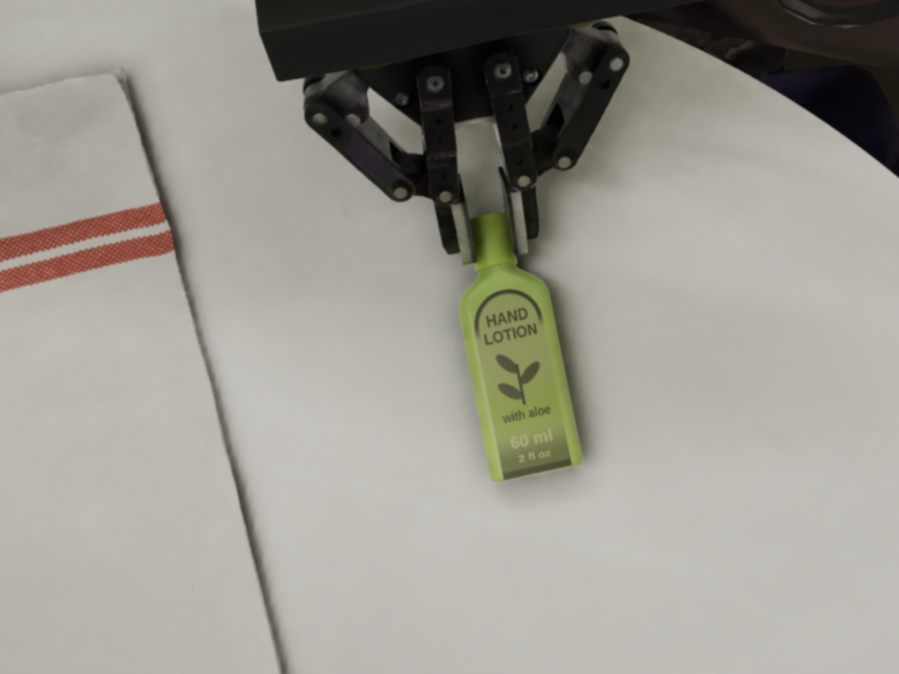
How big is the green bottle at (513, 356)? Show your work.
Real size: about 9.4 cm
Endpoints: (496, 266), (537, 474)
Apparent size = sqrt((537 - 496)^2 + (474 - 266)^2) = 212 px
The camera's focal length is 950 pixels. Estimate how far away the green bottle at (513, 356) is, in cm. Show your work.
Depth = focal length * real size / apparent size = 950 * 9.4 / 212 = 42.1 cm
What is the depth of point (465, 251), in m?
0.422
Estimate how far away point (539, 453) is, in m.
0.418
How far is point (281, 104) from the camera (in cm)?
46.2
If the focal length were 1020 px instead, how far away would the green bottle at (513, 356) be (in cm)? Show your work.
Depth = focal length * real size / apparent size = 1020 * 9.4 / 212 = 45.2 cm
